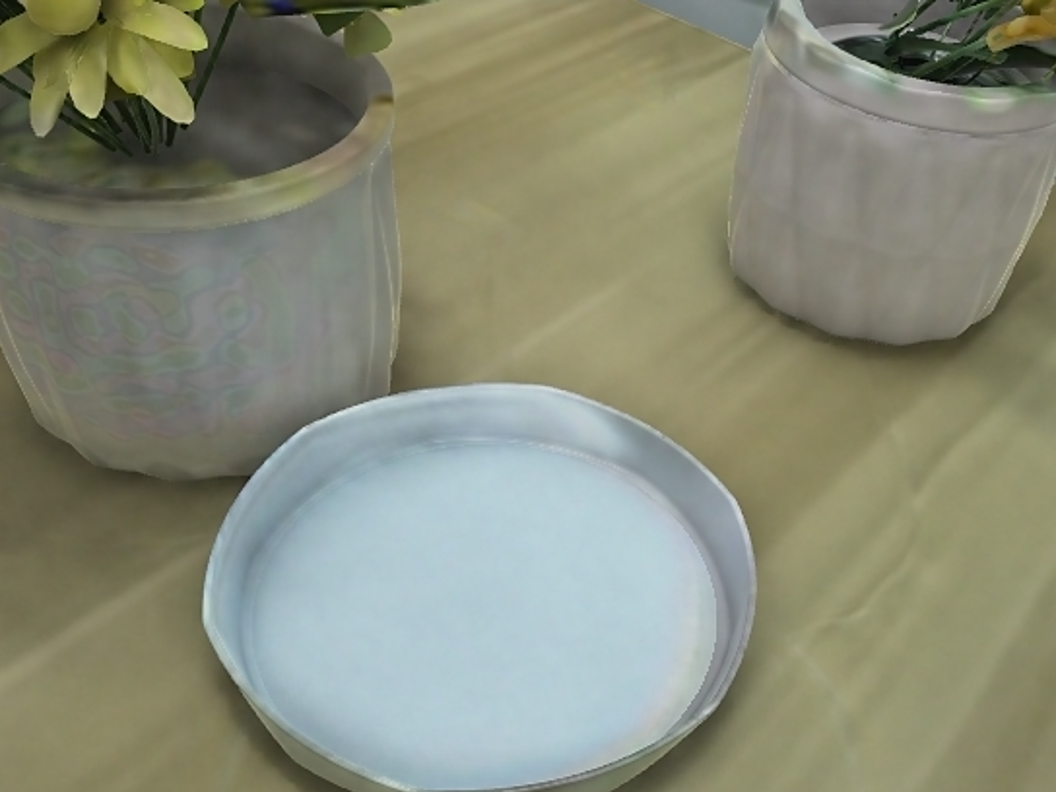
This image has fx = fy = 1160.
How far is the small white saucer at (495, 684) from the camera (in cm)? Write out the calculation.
True span ≈ 11.0 cm
Edge pixels: (204, 599), (755, 599)
Span in pixels = 755 − 204 = 551 px
Depth = focal length × true span / span in pixels = 1160 × 11.0 / 551 = 23.2 cm
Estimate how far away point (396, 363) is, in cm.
30.0
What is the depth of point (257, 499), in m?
0.243
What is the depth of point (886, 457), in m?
0.299
